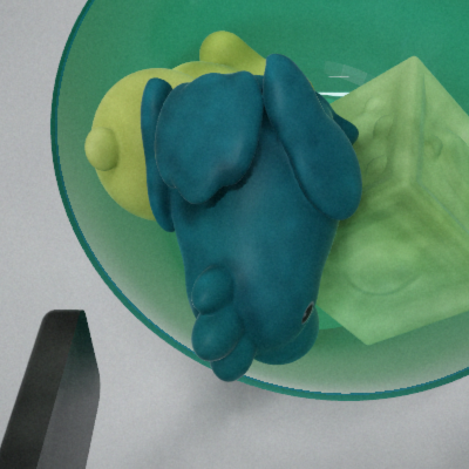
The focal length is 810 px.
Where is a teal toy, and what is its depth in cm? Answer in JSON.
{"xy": [264, 144], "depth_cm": 18.7}
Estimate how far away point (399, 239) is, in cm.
22.1
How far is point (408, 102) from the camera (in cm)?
22.2
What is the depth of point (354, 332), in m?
0.25
